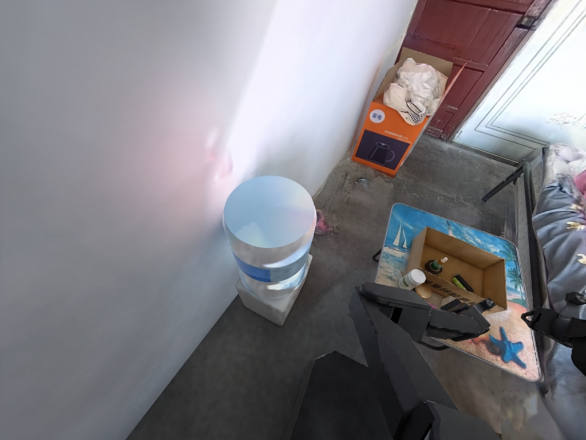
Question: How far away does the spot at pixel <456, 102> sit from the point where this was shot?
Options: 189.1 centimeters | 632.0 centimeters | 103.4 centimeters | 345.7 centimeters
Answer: 189.1 centimeters

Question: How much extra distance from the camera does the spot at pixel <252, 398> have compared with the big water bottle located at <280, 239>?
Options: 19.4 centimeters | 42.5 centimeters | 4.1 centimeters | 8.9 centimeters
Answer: 42.5 centimeters

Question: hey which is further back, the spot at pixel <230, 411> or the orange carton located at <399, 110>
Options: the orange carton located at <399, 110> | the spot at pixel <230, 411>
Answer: the orange carton located at <399, 110>

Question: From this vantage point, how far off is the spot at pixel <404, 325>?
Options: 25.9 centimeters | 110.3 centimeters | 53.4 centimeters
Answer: 53.4 centimeters

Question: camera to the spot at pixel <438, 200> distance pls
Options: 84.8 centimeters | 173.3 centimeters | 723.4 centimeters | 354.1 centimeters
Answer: 173.3 centimeters

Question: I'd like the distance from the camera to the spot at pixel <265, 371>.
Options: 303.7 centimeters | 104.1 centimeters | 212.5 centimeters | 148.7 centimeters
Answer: 104.1 centimeters

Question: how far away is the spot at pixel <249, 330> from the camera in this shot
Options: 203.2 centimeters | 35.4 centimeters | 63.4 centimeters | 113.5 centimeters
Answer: 113.5 centimeters

